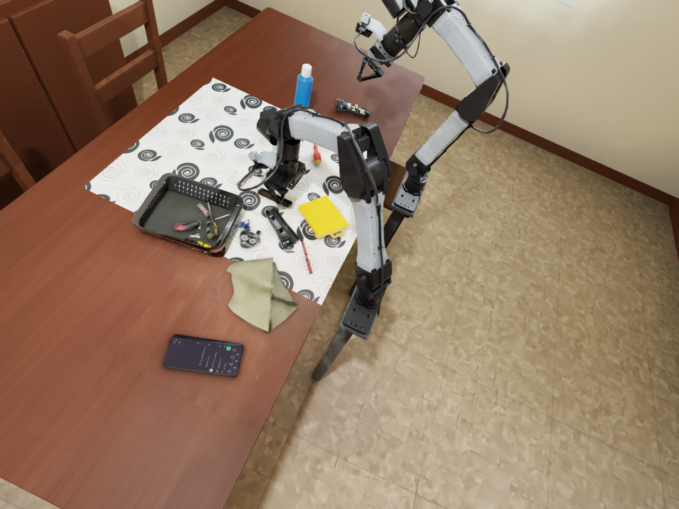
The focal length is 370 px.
closer to viewer the spot at pixel (469,194) vs the black tool basket at (180,208): black tool basket at (180,208)
the black phone at (199,356) distance from lens (cm): 83
nearer of the spot at pixel (134,224) and the blue spray can at (303,97): spot at pixel (134,224)
